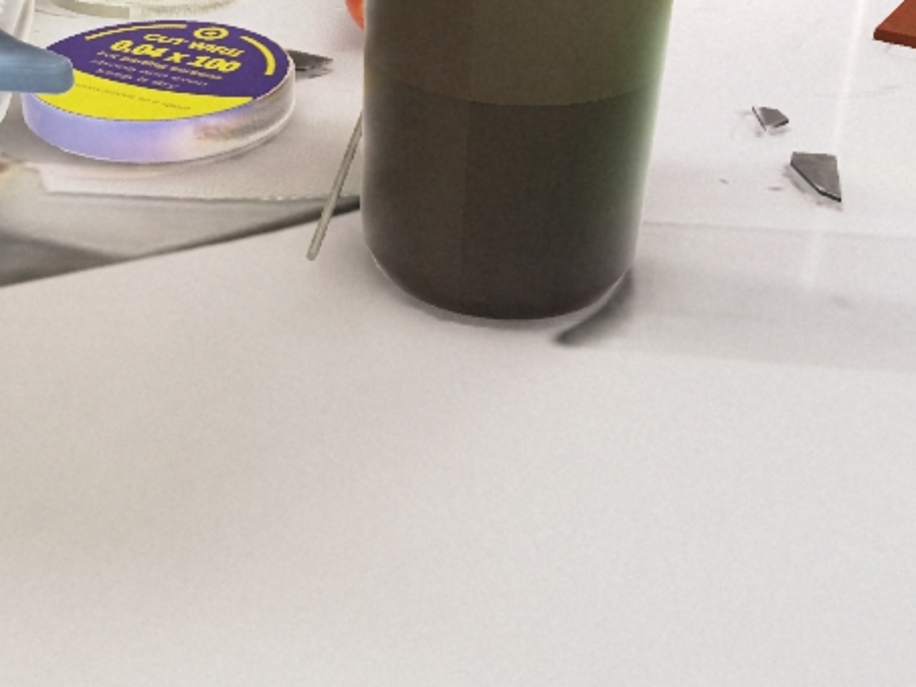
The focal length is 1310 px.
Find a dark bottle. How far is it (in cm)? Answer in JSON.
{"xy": [512, 27], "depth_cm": 15.9}
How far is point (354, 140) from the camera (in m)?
0.199
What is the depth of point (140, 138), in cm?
22.2
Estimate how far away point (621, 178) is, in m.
0.173
